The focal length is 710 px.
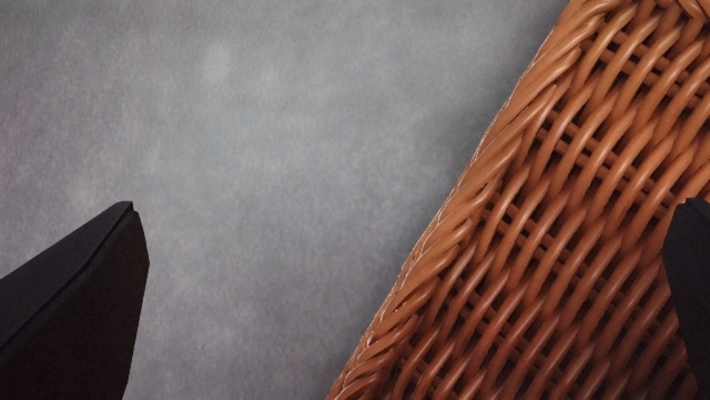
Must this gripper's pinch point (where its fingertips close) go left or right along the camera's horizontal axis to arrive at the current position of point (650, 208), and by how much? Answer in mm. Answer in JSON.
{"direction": "right", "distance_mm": 56}

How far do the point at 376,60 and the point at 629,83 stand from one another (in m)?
0.13

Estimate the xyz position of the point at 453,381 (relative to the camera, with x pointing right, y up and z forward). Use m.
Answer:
(0.025, -0.045, 0.177)

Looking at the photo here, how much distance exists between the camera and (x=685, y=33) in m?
0.15

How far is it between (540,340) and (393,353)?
39mm

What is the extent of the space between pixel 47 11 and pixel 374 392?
1.044ft

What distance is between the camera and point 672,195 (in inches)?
6.02

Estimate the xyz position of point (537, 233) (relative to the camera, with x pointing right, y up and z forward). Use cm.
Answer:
(4.2, -0.8, 16.5)

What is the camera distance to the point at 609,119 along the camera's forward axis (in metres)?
0.16

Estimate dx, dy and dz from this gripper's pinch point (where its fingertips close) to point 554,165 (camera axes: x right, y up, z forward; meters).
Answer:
(0.040, 0.014, 0.074)

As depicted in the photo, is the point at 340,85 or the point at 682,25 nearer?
the point at 682,25

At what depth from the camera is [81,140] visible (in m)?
0.37

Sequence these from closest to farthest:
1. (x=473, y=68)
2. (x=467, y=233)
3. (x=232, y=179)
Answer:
(x=467, y=233) < (x=473, y=68) < (x=232, y=179)

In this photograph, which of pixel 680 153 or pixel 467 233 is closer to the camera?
pixel 680 153

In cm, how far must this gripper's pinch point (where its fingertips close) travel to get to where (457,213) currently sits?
8.2

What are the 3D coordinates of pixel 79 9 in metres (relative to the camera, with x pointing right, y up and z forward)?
(-0.149, 0.103, 0.383)

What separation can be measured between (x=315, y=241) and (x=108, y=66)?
163 mm

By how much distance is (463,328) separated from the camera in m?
0.17

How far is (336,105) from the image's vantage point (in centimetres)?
28.1

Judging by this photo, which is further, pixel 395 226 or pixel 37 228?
pixel 37 228

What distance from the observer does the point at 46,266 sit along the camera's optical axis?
0.07m

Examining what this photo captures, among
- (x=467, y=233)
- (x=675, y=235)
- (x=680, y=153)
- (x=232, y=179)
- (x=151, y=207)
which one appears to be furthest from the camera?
(x=151, y=207)

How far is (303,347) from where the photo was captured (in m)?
0.28

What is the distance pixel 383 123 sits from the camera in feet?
0.88

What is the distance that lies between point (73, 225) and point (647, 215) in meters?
0.30

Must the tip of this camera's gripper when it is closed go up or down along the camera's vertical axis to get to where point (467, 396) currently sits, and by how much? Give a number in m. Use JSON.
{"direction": "down", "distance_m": 0.042}

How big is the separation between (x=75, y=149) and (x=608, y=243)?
30.0 centimetres
